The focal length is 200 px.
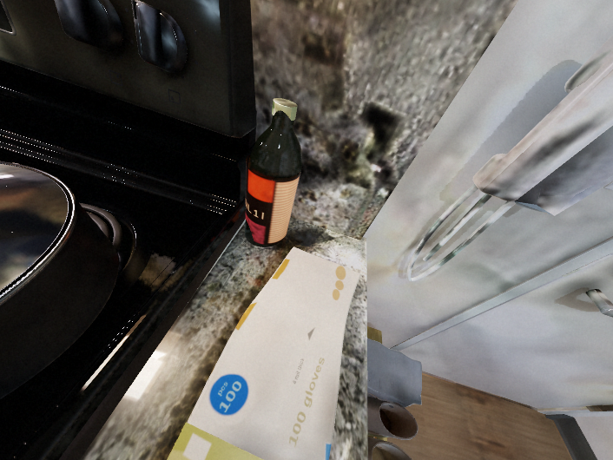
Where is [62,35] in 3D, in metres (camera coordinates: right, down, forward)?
(-0.278, -0.224, 0.226)

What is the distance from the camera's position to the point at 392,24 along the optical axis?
21.9cm

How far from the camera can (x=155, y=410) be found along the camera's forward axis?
22.5 centimetres

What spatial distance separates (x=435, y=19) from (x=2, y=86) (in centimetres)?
61.5

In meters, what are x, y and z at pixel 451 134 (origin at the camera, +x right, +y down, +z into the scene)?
(0.247, -0.165, 0.320)

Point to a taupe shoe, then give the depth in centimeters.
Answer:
(400, 418), 52.3 centimeters

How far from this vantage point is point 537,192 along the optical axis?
1.009 ft

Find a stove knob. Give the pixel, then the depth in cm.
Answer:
[82,2], 18.8 cm

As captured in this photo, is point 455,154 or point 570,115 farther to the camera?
point 455,154

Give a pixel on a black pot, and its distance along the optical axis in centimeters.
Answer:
[75, 278], 17.3 centimeters

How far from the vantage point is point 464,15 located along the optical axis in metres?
0.201

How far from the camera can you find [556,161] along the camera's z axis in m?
0.250

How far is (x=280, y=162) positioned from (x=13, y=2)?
33.0 centimetres

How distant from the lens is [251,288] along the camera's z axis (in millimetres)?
337

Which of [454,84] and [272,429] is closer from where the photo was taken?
[272,429]

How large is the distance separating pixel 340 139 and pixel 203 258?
28.7cm

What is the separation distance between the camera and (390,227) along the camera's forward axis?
48.3 centimetres

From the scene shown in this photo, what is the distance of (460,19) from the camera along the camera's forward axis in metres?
0.203

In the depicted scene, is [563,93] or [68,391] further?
[563,93]

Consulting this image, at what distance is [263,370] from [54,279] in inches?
7.77
